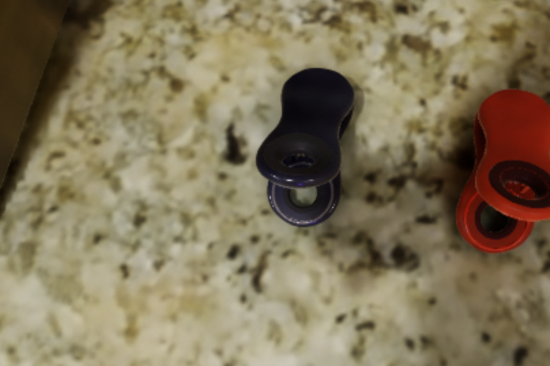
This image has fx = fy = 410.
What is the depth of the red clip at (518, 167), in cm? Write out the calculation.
True size ≈ 7.0 cm
Opposite edges: (502, 252), (533, 94)
Apparent size = √((533 - 502)² + (252 - 94)²) = 161 px
Depth = focal length × true size / apparent size = 410 × 7.0 / 161 = 17.8 cm
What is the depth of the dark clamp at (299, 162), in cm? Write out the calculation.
True size ≈ 7.1 cm
Opposite edges: (290, 224), (314, 68)
Apparent size = √((314 - 290)² + (224 - 68)²) = 158 px
Depth = focal length × true size / apparent size = 410 × 7.1 / 158 = 18.4 cm
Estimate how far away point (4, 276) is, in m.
0.19
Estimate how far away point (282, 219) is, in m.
0.18
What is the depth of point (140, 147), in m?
0.20
